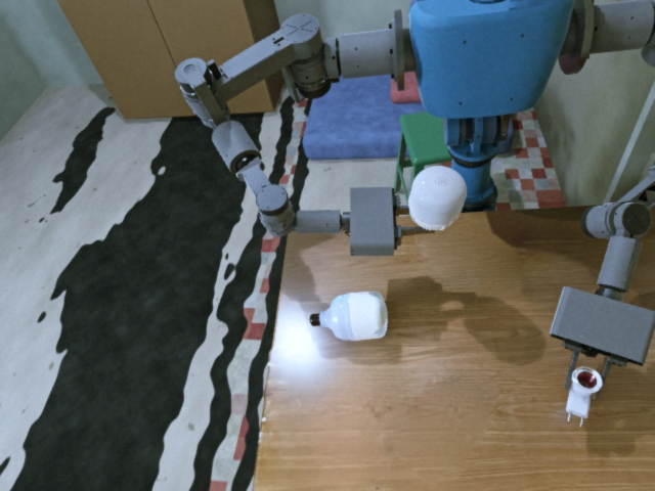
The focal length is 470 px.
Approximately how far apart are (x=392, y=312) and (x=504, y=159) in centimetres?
162.9

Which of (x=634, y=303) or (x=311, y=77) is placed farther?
(x=311, y=77)

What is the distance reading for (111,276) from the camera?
2236 mm

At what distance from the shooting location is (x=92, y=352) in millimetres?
1981

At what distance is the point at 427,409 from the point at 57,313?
1900 mm

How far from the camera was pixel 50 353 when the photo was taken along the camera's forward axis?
2010 mm

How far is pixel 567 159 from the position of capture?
2.06 m

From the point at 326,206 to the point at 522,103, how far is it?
136.1 centimetres

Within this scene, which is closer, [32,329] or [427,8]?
[427,8]

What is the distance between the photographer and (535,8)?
0.88 meters

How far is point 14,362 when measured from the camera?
200.7 cm

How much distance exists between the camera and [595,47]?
3.153ft

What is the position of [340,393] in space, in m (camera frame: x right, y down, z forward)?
(0.025, 0.283, 0.907)

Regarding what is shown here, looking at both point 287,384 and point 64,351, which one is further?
point 64,351

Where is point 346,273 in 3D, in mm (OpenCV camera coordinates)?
(43, 64, 1083)

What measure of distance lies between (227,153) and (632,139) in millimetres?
1151

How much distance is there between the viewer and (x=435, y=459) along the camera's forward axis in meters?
0.81
